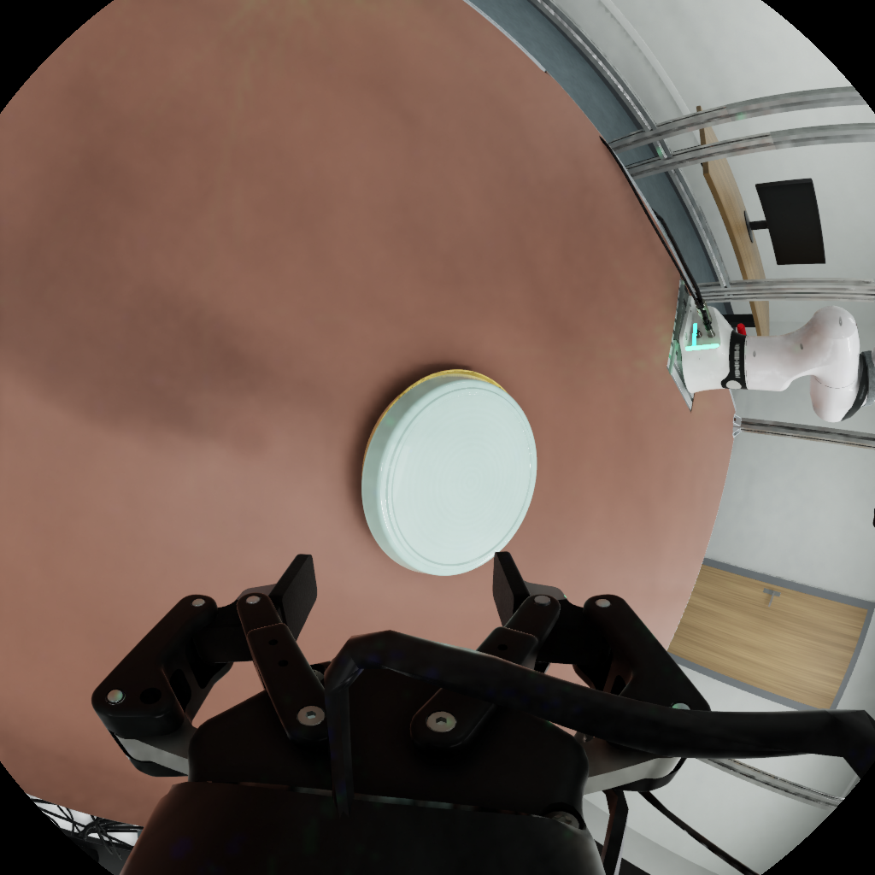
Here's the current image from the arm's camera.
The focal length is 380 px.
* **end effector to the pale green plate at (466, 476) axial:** 156 mm.
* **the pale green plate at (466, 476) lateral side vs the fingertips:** Right.
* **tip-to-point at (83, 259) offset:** 232 mm left / 180 mm up / 31 mm forward.
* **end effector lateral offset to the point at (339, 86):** 73 mm left.
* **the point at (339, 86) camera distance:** 234 mm.
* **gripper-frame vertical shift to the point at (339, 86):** 372 mm up.
